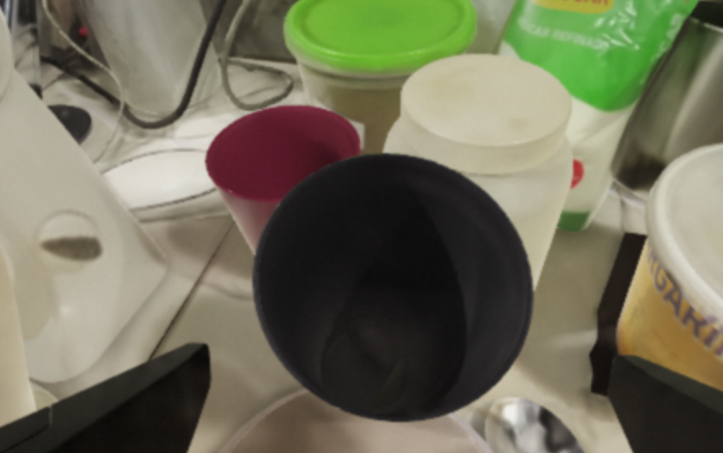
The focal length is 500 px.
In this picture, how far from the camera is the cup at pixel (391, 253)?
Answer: The depth of the cup at pixel (391, 253) is 206 millimetres.
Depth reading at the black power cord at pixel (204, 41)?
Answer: Looking through the camera, the black power cord at pixel (204, 41) is about 430 millimetres away.
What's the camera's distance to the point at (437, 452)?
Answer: The point at (437, 452) sits 243 millimetres from the camera.
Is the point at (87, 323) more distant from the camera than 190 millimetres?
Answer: Yes.
